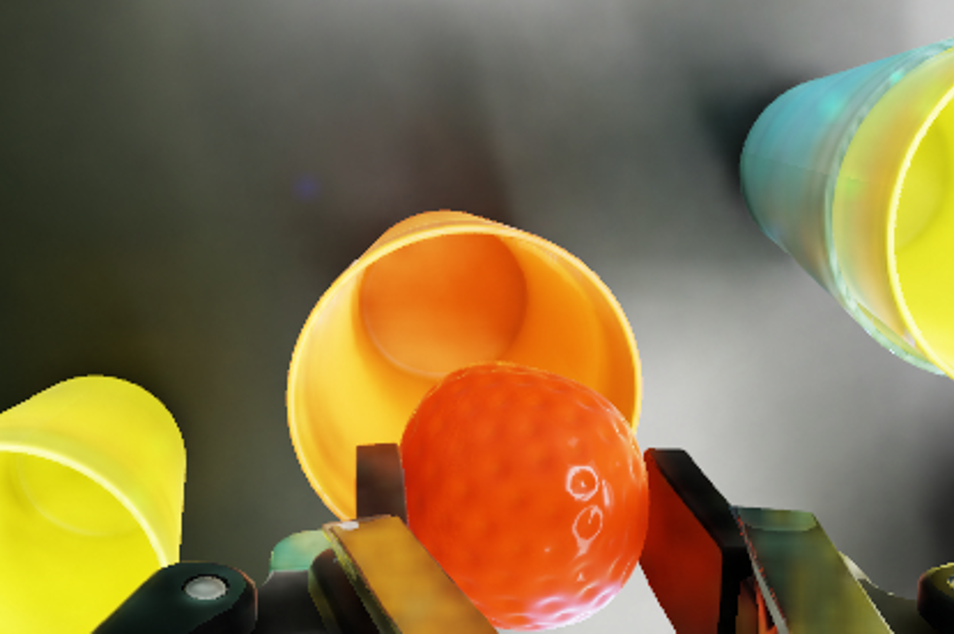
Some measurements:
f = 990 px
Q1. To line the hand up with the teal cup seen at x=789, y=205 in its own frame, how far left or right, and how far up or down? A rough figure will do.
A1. Move 8 cm right and 4 cm up.

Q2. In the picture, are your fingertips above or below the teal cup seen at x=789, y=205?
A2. In the picture, the fingertips are below the teal cup seen at x=789, y=205.

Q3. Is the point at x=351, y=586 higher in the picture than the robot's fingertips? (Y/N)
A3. N.

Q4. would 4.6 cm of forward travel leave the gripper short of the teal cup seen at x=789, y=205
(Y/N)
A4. Y

